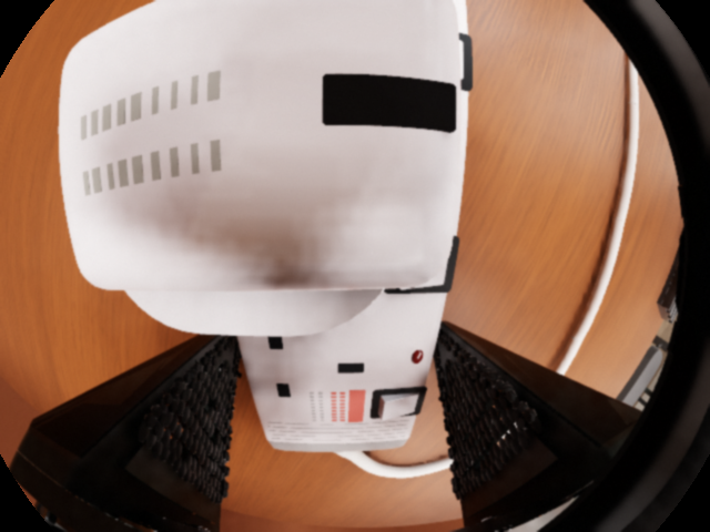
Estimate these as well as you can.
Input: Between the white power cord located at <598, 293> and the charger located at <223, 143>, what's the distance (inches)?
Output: 7.8 inches or so.
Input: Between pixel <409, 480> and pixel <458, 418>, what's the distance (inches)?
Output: 6.4 inches or so.
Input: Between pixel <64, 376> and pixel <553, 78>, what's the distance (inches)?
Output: 13.6 inches or so.
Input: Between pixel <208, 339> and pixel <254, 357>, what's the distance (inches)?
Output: 0.6 inches or so.
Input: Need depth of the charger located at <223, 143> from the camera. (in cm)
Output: I'd say 2.2 centimetres.
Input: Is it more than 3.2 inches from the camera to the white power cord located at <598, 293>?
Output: Yes.
